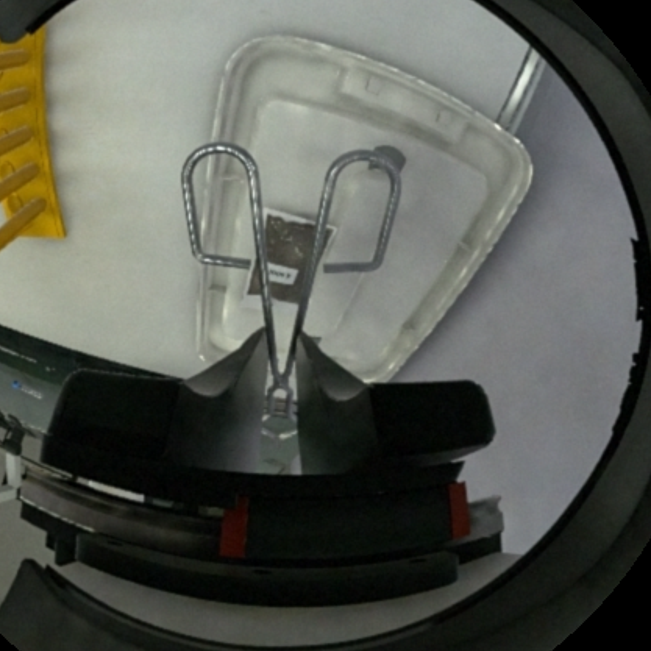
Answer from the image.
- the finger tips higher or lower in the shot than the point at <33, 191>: lower
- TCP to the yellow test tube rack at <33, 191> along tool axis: 10.1 centimeters
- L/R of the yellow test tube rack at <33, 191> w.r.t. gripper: left
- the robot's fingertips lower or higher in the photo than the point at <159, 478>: higher
